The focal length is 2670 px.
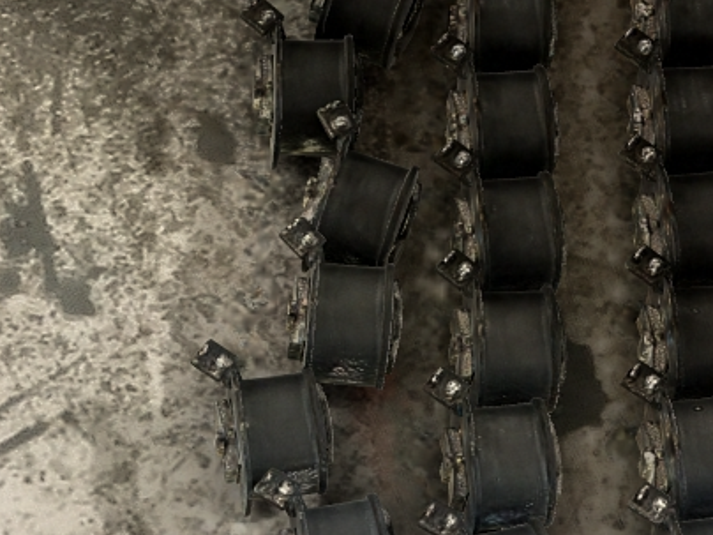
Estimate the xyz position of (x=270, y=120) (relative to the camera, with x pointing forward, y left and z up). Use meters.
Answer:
(0.680, 0.022, 0.037)

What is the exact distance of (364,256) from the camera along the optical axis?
2.172 ft

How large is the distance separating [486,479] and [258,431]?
0.06 meters

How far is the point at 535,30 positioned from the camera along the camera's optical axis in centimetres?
68.1

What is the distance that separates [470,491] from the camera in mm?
636

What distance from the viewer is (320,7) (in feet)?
2.27

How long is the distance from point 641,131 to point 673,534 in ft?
0.36

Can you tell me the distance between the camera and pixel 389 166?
2.191ft

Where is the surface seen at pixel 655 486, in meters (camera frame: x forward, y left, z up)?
(0.637, -0.071, -0.052)

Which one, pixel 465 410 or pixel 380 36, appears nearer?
pixel 465 410

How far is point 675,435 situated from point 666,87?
0.310 feet

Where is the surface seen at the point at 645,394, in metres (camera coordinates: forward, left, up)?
(0.639, -0.069, -0.030)

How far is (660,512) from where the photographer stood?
2.058ft

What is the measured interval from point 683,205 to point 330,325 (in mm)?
93

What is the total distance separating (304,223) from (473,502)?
0.270 ft

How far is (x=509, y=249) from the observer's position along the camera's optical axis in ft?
2.15

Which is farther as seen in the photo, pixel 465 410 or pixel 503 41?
pixel 503 41

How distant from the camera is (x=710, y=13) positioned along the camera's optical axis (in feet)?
2.23

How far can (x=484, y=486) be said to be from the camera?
24.87 inches

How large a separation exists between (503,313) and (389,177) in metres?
0.05
